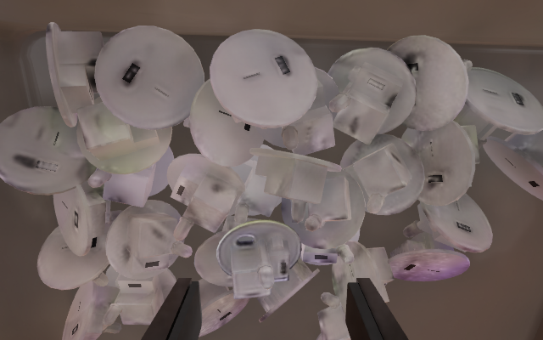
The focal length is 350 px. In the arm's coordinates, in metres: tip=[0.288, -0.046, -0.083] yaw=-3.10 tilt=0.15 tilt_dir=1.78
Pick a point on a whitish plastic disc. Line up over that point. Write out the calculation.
Whitish plastic disc: pixel (153, 240)
Going straight down, the gripper lands at: (273, 284)
Error right in the picture ≈ -0.045 m
Error up in the picture ≈ 0.004 m
Picture right, in the arm's axes = (cos(yaw), sin(yaw)) = (cos(-3.10), sin(-3.10)) = (-0.999, -0.042)
Picture up, in the arm's axes = (-sin(yaw), cos(yaw)) = (0.042, -0.999)
Move = error right × picture right + error up × picture up = -0.045 × (-0.999, -0.042) + 0.004 × (0.042, -0.999) = (0.045, -0.002) m
New position = tip + move = (0.288, -0.046) + (0.045, -0.002) = (0.333, -0.048) m
Distance to move = √(0.045² + (-0.002)²) = 0.045 m
Lined up before the move (within 0.02 m)? 0.045 ≥ 0.02, so no
